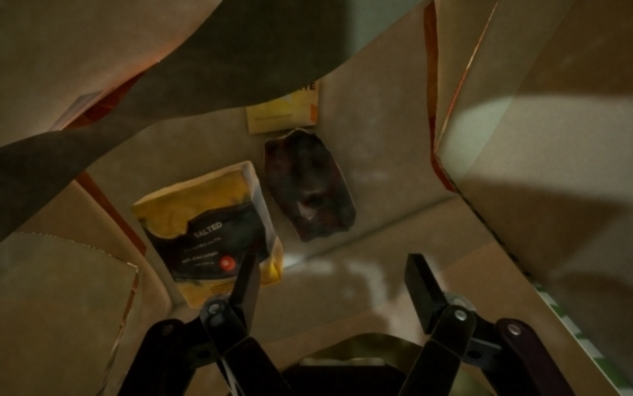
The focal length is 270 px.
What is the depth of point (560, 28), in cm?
15.0
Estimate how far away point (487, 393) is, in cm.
14.6
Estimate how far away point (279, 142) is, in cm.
32.6
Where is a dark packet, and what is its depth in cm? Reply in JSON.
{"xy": [315, 200], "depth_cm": 36.8}
